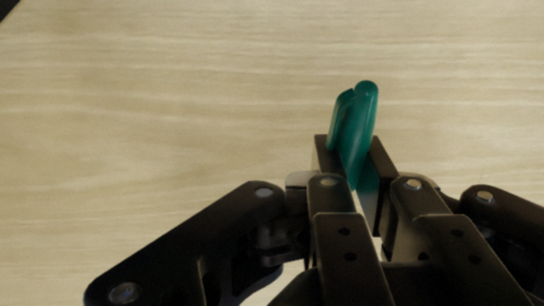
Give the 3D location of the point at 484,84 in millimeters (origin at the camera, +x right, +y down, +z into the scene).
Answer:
(119, -39, 250)

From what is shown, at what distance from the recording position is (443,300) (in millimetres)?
88

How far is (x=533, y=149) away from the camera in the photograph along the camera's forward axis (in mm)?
268

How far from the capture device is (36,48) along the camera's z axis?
24.3 cm

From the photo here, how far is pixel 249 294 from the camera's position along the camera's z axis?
12.1cm

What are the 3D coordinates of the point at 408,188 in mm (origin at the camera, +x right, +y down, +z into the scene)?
(39, 10, 126)

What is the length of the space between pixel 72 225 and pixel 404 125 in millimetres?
225

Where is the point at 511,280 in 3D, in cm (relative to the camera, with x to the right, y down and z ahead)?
(4.5, 2.4, 8.4)

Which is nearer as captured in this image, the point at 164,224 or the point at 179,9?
the point at 179,9

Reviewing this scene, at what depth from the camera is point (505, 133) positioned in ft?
0.864

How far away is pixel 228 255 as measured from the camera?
107 millimetres

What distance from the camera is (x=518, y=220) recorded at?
0.112m

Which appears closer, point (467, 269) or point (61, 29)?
point (467, 269)

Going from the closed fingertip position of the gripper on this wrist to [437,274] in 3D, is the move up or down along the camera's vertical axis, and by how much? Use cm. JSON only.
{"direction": "down", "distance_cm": 2.3}

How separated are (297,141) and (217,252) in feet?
0.558

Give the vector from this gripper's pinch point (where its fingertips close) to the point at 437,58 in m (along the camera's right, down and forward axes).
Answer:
(0.063, -0.054, 0.071)

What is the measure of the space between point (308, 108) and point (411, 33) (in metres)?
0.069

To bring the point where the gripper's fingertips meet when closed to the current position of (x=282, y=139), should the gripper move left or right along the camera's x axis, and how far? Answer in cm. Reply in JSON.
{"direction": "left", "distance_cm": 2.1}

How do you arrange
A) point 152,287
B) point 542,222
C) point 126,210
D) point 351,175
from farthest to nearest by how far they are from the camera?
1. point 126,210
2. point 351,175
3. point 542,222
4. point 152,287

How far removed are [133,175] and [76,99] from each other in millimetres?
57

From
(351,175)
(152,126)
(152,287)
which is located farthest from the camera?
(152,126)

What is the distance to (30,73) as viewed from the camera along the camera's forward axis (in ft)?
0.818

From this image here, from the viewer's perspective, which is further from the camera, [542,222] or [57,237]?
[57,237]

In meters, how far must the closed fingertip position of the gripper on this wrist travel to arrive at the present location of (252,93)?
0.097

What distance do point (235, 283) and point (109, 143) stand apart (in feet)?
0.585

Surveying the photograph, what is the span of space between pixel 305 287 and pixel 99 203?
0.232 m

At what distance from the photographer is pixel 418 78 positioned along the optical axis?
9.78 inches
